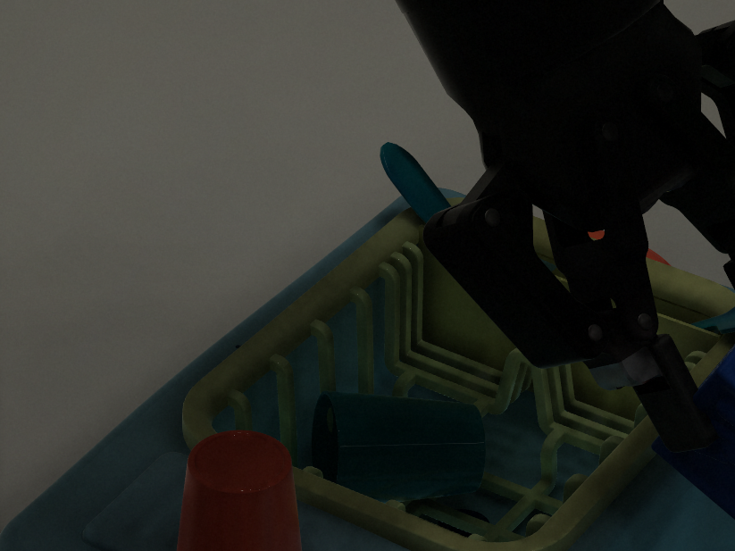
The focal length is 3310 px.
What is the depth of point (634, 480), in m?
1.078
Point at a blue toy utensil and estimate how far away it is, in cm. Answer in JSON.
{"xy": [396, 156], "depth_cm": 118.6}
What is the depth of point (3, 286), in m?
1.325
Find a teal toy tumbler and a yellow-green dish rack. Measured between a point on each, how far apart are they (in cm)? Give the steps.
Teal toy tumbler: pixel (430, 458), depth ≈ 112.6 cm
Yellow-green dish rack: pixel (463, 362), depth ≈ 118.8 cm
Offset across the image ≈ 3.2 cm
Depth offset = 118.8 − 112.6 = 6.2 cm
Distance = √(offset across the image² + depth offset²) = √(3.2² + 6.2²) = 7.0 cm
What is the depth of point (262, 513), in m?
0.974
